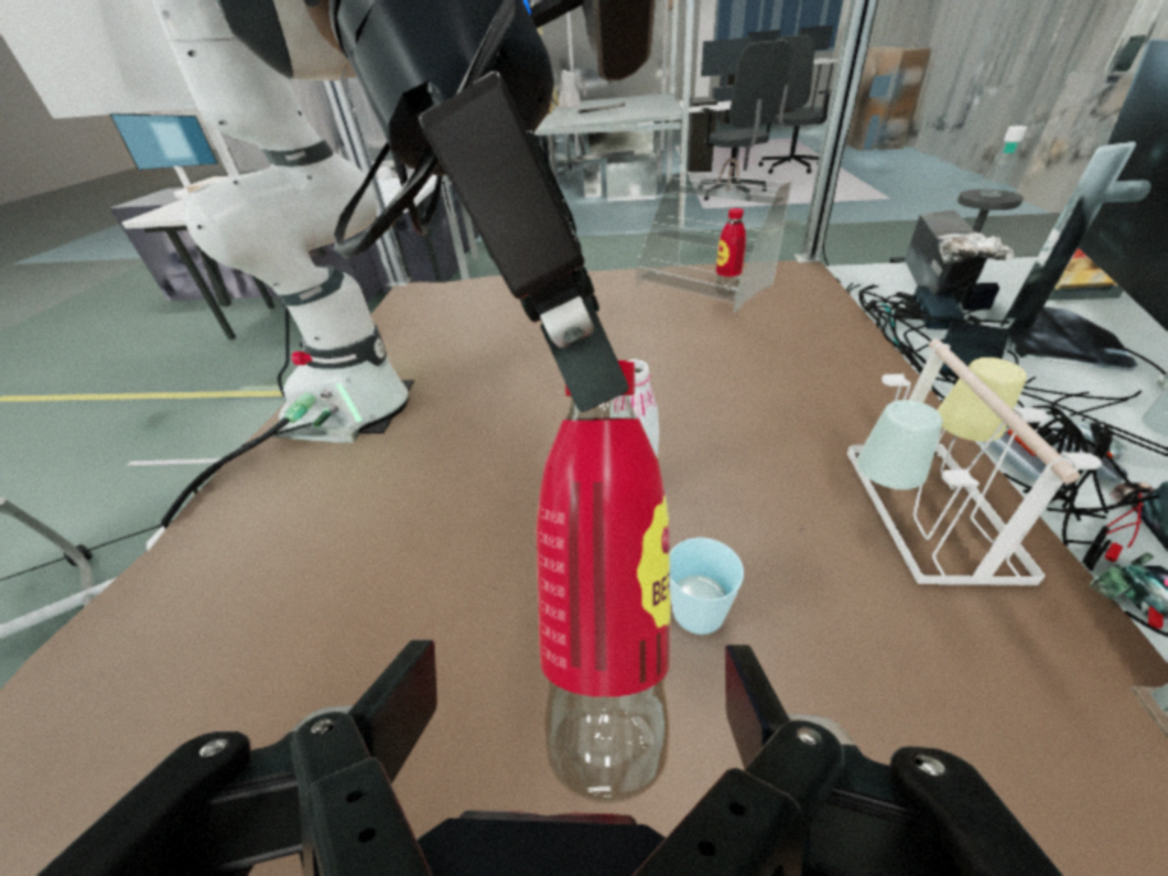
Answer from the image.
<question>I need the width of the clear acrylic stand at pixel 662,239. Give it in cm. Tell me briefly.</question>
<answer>Probably around 31.6 cm.</answer>
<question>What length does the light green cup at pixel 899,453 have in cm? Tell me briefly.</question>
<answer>Maybe 10.3 cm.</answer>
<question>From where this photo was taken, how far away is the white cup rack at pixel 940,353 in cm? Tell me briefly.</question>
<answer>Somewhere near 61.0 cm.</answer>
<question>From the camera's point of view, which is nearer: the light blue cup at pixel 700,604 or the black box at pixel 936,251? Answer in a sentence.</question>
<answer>The light blue cup is the nearer one.</answer>
